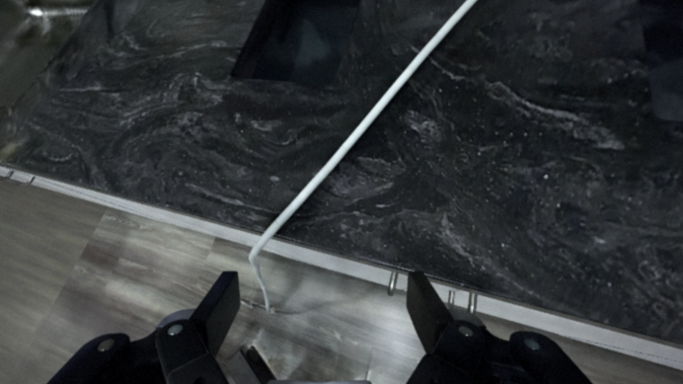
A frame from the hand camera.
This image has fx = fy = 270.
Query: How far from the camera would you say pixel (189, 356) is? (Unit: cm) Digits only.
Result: 8.1
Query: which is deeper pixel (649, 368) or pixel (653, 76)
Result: pixel (649, 368)
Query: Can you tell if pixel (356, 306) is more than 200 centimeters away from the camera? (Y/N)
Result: N.
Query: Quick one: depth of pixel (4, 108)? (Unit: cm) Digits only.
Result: 40.1
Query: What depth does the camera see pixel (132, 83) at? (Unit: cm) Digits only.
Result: 37.3
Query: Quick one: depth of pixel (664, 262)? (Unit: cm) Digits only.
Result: 21.1
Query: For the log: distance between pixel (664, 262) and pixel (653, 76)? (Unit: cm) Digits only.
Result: 49.7
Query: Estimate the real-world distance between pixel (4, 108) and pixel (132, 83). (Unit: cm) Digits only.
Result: 23.7
